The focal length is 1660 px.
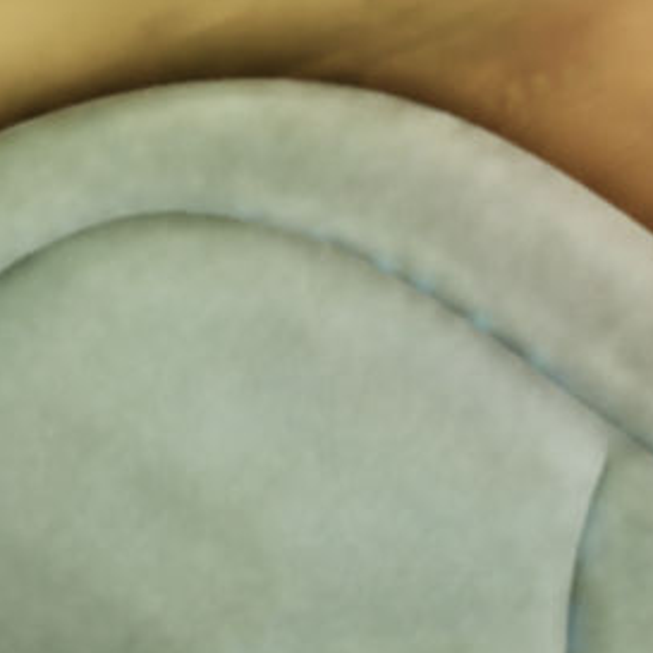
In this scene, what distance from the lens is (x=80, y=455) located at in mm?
111

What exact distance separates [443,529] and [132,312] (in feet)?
0.091

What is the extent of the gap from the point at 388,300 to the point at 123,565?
28 millimetres

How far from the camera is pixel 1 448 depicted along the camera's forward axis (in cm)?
11.1

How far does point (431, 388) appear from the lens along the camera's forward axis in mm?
111

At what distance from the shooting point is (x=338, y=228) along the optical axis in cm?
10.4

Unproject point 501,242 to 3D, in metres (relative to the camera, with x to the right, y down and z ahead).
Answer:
(0.011, -0.005, 0.105)

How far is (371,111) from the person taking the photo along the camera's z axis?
0.102m

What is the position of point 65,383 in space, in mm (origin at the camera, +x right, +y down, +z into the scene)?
(-17, 4, 108)

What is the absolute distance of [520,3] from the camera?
10.5 centimetres

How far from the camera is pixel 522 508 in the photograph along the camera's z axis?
0.117 meters

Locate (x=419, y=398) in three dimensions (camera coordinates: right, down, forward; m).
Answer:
(0.006, 0.005, 0.111)

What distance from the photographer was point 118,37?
0.104 metres

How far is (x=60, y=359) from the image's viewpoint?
0.107 m

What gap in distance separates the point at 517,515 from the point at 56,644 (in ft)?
0.114
